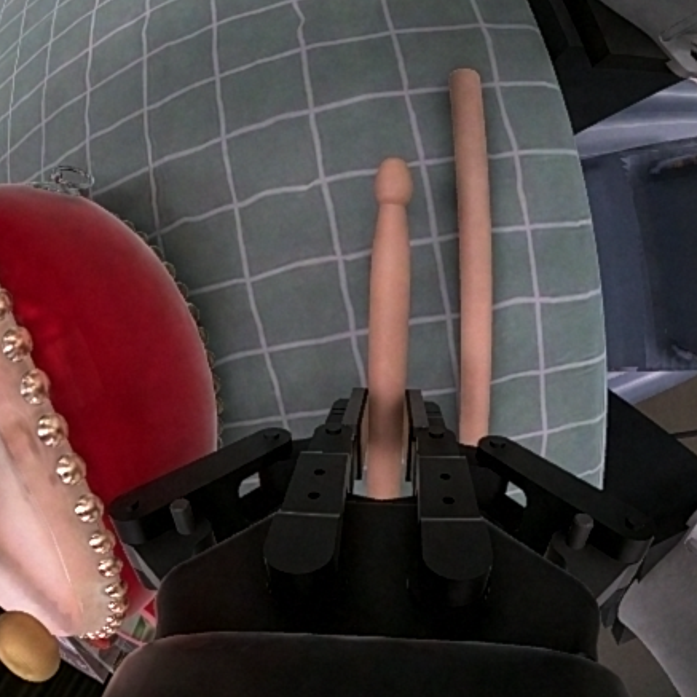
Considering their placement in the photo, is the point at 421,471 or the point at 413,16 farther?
the point at 413,16

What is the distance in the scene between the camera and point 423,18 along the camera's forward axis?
0.142 meters

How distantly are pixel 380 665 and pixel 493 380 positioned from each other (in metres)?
0.184

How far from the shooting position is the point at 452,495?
0.239 feet

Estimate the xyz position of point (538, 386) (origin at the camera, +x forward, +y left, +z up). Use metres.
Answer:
(0.187, -0.104, -0.021)

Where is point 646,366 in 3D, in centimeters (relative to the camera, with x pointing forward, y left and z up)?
(32.9, -33.4, -1.9)

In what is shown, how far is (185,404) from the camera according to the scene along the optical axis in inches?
5.52

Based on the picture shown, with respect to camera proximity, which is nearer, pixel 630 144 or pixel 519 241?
pixel 519 241

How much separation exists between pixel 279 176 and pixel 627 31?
0.209 metres

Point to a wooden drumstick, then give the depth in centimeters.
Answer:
(385, 330), 13.7 centimeters

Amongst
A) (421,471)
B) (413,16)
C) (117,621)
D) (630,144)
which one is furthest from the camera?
(630,144)

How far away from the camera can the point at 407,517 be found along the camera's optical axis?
7.5 cm

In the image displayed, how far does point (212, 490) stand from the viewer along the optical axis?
0.086 metres

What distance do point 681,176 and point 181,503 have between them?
0.385 metres

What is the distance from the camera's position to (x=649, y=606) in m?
0.180

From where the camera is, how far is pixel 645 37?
4.22 inches

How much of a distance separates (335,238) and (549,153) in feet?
0.390

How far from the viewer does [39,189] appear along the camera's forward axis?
113mm
